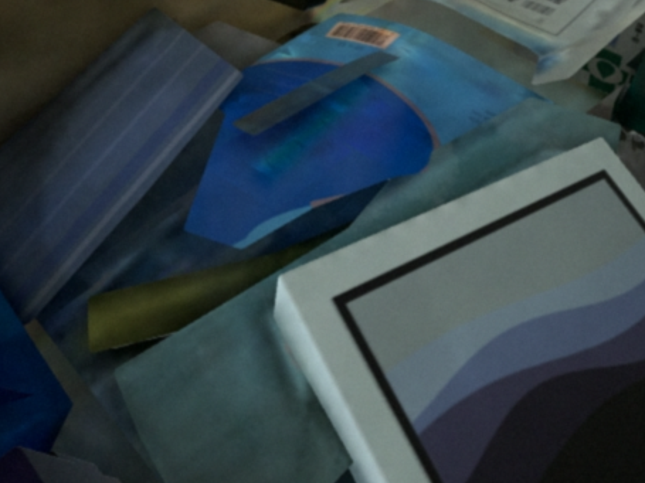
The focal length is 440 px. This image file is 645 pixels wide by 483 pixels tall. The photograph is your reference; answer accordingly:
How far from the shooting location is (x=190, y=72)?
159 mm

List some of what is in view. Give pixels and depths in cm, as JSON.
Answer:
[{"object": "striped packet", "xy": [88, 150], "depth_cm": 15.4}, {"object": "light blue packet", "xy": [356, 89], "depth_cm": 15.5}]

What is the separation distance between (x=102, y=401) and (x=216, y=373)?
4.7 centimetres

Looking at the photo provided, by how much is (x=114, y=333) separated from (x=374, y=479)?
0.300ft

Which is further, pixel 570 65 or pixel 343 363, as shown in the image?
pixel 570 65

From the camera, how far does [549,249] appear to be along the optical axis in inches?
3.77

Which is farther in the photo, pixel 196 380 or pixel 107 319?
pixel 107 319

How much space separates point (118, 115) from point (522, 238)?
0.136 meters

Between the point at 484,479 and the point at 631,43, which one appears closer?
the point at 484,479

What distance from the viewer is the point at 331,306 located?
3.29 inches

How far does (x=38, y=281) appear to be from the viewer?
13.7 cm

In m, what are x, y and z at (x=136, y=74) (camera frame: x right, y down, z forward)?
(-0.064, -0.058, 0.163)

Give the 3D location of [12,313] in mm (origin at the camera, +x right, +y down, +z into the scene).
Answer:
(-85, 20, 129)

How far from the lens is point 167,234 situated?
16.0cm

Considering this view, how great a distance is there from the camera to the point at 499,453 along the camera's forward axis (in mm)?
76

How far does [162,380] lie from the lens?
108mm

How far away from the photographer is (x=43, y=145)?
0.524 feet

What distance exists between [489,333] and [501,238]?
2.3 centimetres
